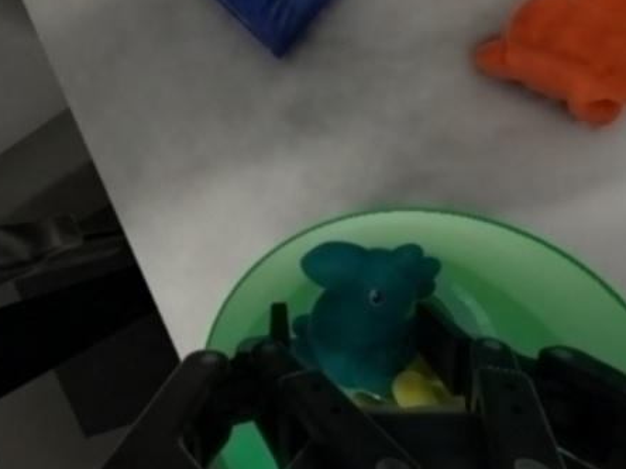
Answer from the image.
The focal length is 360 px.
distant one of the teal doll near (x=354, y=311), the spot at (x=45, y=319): The spot at (x=45, y=319).
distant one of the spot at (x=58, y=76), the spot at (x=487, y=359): The spot at (x=58, y=76).
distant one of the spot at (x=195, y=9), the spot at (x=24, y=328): The spot at (x=24, y=328).
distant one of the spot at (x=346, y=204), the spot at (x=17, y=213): The spot at (x=17, y=213).
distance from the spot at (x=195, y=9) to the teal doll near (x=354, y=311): 0.189 meters.
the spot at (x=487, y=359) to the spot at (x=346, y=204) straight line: 0.109 meters.
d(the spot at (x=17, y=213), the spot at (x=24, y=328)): 1.118 meters.
